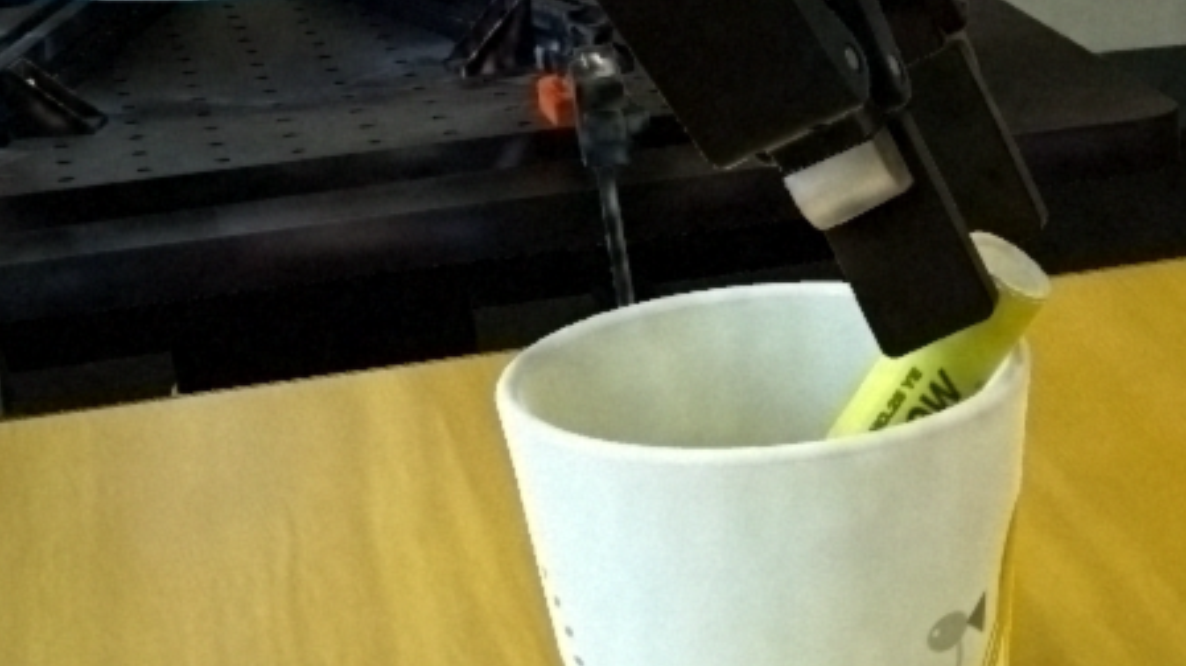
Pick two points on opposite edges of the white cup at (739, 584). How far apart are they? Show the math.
Actual span ~ 8.4 cm
Edges: (542, 584), (1013, 584)
Apparent span = 1013 - 542 = 471 px
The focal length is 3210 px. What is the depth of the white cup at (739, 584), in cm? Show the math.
Depth = focal length * actual span / apparent span = 3210 * 8.4 / 471 = 57.2 cm
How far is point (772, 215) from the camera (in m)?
1.061
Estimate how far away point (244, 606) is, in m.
0.725
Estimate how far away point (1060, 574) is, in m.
0.712
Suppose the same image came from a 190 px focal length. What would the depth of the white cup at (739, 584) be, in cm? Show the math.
Depth = focal length * actual span / apparent span = 190 * 8.4 / 471 = 3.4 cm
